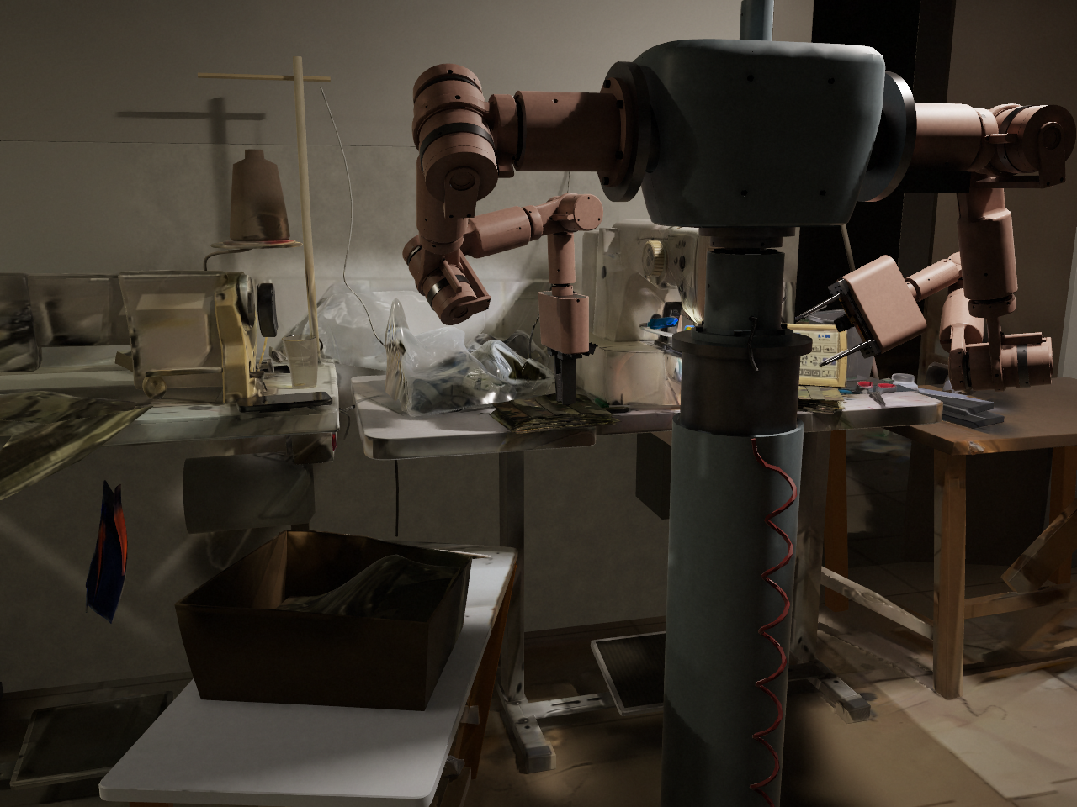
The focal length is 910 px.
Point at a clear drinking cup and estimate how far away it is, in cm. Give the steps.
Location: (304, 355)
Endpoints: (298, 334), (304, 389)
Apparent size = sqrt((304 - 298)**2 + (389 - 334)**2) = 55 px
Physical size ~ 11.2 cm
Distance from the camera = focal length * physical size / apparent size = 910 * 11.2 / 55 = 185.3 cm
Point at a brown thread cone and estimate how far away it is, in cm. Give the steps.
Location: (256, 202)
Endpoints: (259, 149), (259, 241)
Apparent size = 241 - 149 = 92 px
Physical size ~ 16.0 cm
Distance from the camera = focal length * physical size / apparent size = 910 * 16.0 / 92 = 158.3 cm
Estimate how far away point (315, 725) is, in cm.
113.5
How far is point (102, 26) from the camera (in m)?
1.868
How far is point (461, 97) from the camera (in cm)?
103.8
